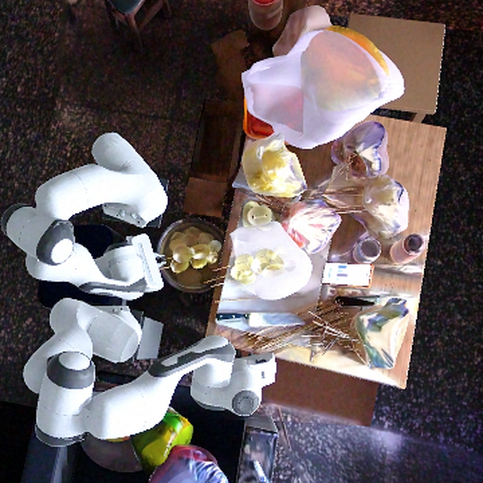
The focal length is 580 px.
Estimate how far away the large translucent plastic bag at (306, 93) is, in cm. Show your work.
Actual size ≈ 43.0 cm
Opposite edges: (262, 120), (379, 51)
Apparent size = √((379 - 262)² + (120 - 51)²) = 136 px
Distance from the camera = focal length · actual size / apparent size = 580 · 43.0 / 136 = 183.4 cm
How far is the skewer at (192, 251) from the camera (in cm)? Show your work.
Actual size ≈ 18.3 cm
Opposite edges: (173, 255), (221, 247)
Apparent size = √((221 - 173)² + (255 - 247)²) = 49 px
Distance from the camera = focal length · actual size / apparent size = 580 · 18.3 / 49 = 216.6 cm
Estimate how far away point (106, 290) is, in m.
1.702
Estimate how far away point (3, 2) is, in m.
2.696
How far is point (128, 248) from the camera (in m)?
1.811
